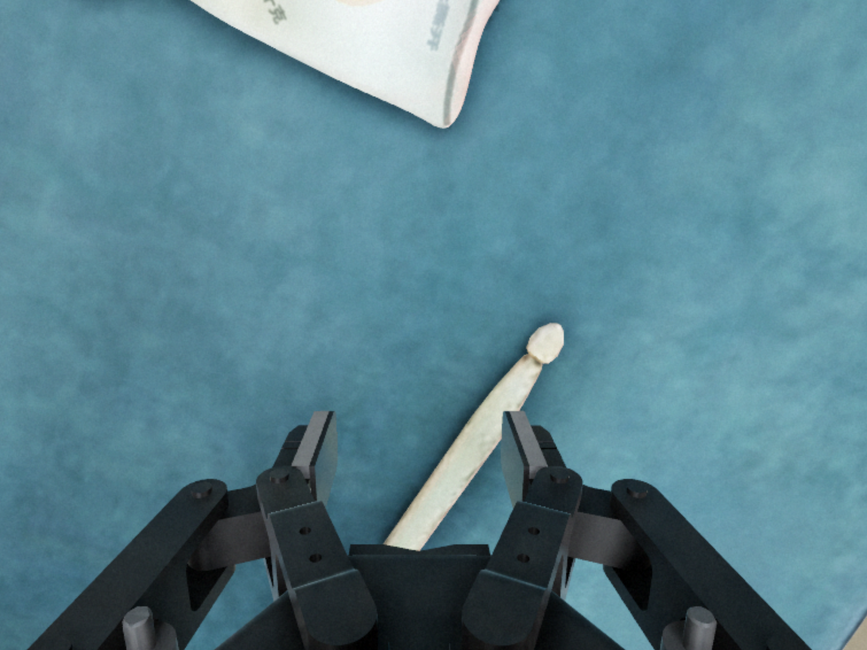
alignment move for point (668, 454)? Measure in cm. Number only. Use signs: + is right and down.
+12, +4
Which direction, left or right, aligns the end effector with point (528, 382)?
right
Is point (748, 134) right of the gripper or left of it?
right
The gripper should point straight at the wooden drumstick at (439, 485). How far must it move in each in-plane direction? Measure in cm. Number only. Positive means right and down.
+1, +5
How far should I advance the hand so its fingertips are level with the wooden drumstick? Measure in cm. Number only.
5
